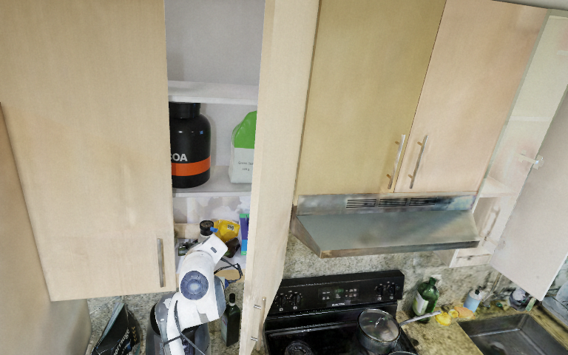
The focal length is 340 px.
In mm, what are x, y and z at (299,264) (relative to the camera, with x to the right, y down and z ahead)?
(81, 441, 1732)

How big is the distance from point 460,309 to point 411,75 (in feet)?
5.50

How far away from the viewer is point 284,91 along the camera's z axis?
2.551 feet

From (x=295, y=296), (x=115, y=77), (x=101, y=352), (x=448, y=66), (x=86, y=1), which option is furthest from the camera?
(x=295, y=296)

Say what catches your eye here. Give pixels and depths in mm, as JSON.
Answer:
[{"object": "dark tall bottle", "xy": [228, 323], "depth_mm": 1656}, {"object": "pot", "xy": [388, 348], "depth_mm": 1697}, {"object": "green bottle", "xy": [430, 290], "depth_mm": 1932}, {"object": "open cabinet door", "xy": [267, 233], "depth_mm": 921}]

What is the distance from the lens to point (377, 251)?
1202mm

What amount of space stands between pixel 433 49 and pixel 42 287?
4.773 feet

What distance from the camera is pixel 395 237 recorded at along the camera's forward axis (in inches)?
48.76

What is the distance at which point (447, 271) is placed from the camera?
2021 mm

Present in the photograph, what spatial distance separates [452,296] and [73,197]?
2.14 metres

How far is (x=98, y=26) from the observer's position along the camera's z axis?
842 mm

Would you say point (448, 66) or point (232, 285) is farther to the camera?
point (232, 285)

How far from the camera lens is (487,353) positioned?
208.2cm

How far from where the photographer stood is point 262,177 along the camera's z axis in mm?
756

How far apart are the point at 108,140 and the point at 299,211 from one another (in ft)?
2.13

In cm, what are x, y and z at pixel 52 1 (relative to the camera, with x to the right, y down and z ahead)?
(-54.3, -41.3, 79.9)

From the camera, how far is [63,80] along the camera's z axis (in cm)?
87.6

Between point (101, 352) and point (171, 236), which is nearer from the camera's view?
point (171, 236)
